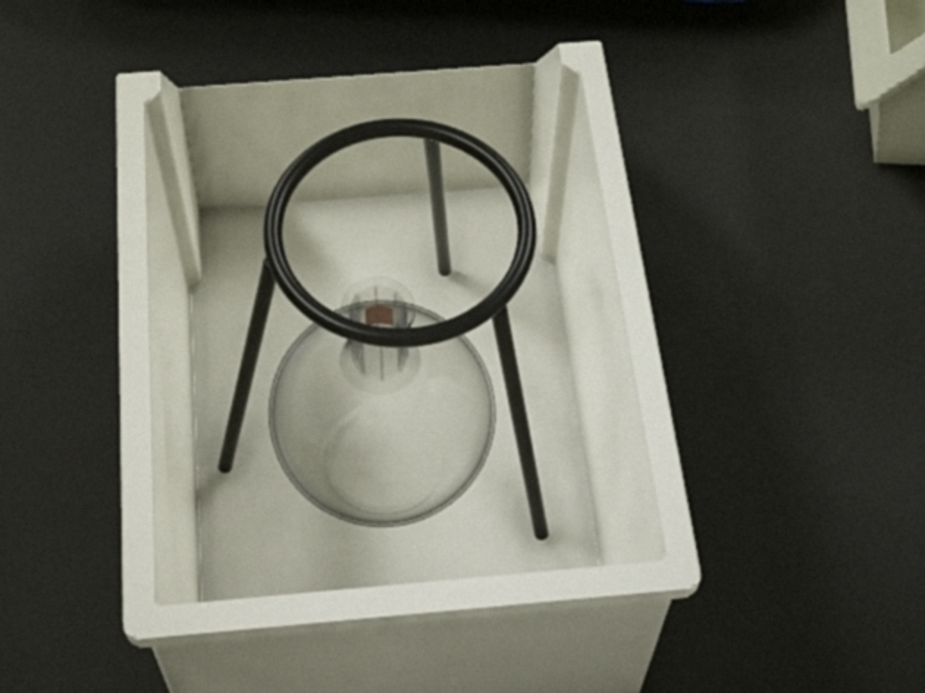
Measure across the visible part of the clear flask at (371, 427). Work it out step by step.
Physical span: about 7.4 cm
Endpoints: (268, 419), (493, 437)
Apparent span = sqrt((493 - 268)^2 + (437 - 419)^2) = 226 px
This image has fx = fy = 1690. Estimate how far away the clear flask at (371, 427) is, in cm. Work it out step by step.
Depth = focal length * physical span / apparent span = 1690 * 7.4 / 226 = 55.3 cm
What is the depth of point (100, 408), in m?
0.615
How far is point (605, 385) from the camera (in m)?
0.548
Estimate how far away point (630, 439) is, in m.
0.508
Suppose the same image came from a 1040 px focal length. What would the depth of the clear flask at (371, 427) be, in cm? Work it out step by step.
Depth = focal length * physical span / apparent span = 1040 * 7.4 / 226 = 34.1 cm
